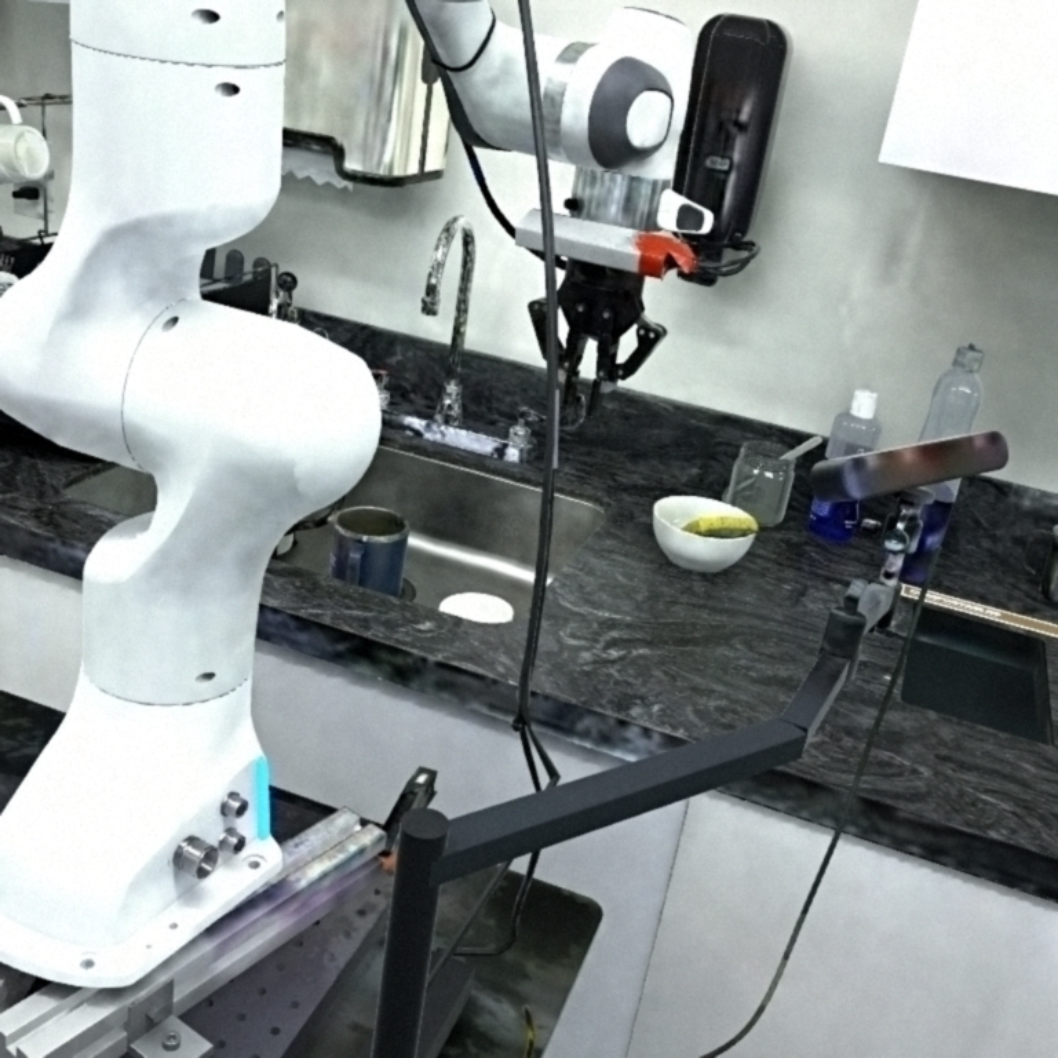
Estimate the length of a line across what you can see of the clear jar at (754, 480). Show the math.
Real span: about 7.3 cm
Endpoints: (731, 475), (790, 490)
Apparent span = sqrt((790 - 731)^2 + (490 - 475)^2) = 61 px
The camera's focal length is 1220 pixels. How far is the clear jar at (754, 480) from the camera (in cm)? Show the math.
Distance = focal length * real span / apparent span = 1220 * 7.3 / 61 = 146.0 cm
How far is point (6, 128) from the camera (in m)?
1.40
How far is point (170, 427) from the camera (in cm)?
68.7
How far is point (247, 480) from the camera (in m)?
0.69
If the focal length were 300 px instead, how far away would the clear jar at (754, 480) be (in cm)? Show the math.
Distance = focal length * real span / apparent span = 300 * 7.3 / 61 = 35.9 cm
